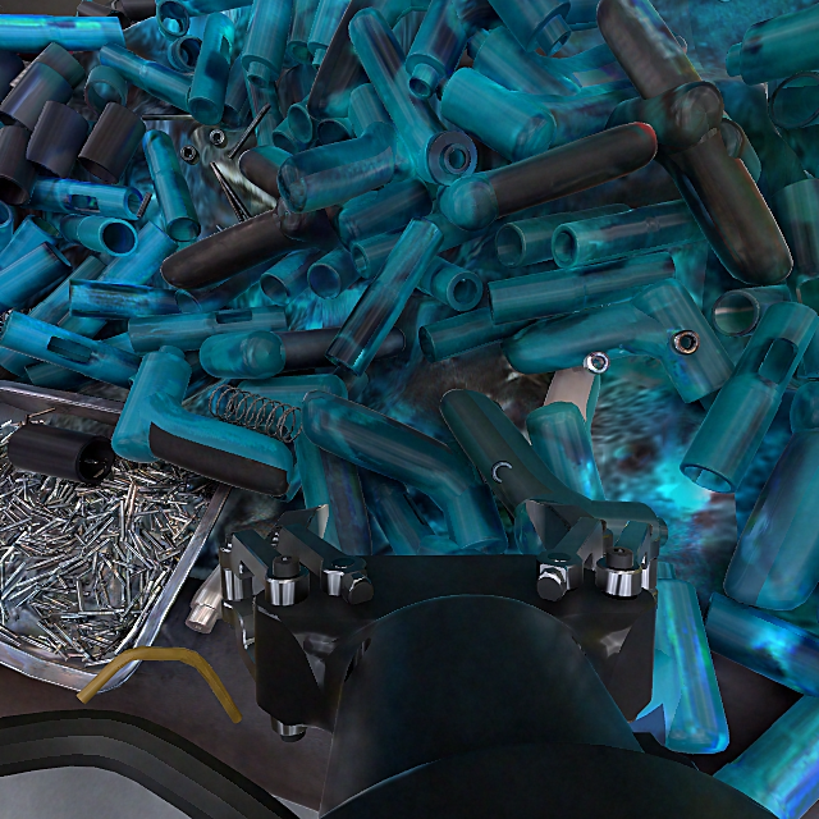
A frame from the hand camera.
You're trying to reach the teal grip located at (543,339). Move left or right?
Right

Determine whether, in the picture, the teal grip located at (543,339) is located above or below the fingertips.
Above

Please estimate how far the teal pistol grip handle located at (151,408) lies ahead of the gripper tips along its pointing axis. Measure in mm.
113mm

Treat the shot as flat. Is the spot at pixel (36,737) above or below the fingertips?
Below

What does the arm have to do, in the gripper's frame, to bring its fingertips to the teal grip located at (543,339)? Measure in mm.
Right 89mm; up 80mm; forward 132mm

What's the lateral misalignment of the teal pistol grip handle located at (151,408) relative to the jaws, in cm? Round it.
Left 18cm

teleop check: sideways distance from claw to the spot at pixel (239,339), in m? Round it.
Left 0.12m

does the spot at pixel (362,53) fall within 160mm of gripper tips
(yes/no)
No

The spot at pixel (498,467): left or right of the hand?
Right

